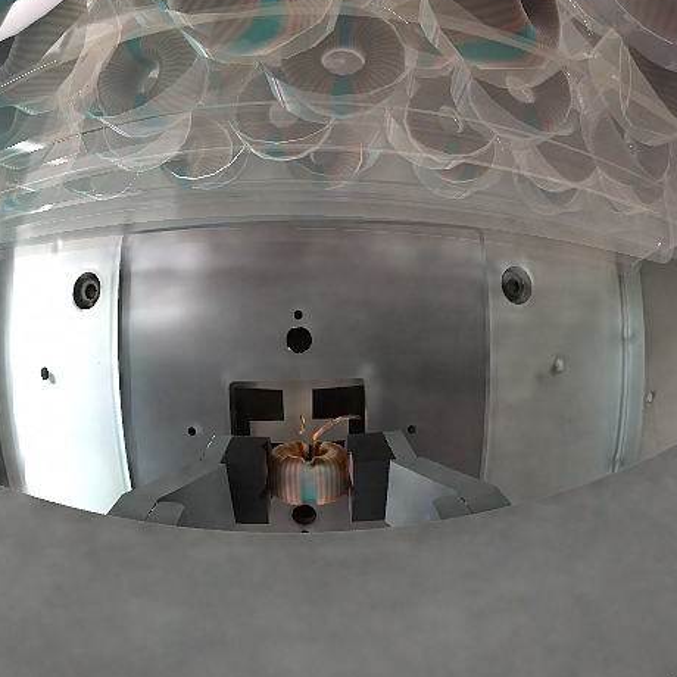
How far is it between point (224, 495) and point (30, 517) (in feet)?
0.144

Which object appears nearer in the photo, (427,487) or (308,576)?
(308,576)

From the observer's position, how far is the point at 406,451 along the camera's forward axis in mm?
75

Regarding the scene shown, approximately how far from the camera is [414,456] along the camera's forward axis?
7.2 centimetres

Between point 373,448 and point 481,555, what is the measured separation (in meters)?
0.047

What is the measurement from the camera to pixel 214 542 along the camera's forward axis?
0.113 ft

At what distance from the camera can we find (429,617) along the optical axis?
24 millimetres

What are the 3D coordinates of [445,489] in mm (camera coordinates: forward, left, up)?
(58, -20, -29)

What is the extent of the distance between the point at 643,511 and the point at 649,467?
15mm

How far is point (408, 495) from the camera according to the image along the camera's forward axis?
0.220ft

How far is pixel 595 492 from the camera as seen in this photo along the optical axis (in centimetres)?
3.8

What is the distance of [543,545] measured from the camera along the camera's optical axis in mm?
30

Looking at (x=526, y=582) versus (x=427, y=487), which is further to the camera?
(x=427, y=487)

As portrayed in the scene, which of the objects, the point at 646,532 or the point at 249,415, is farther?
the point at 249,415

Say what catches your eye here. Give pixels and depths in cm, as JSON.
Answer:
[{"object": "untrimmed coil", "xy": [309, 473], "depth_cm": 7.4}]

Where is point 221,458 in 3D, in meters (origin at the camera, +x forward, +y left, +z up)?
(0.071, 0.026, -0.027)

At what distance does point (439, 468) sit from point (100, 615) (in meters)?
0.063

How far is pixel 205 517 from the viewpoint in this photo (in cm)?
6.2
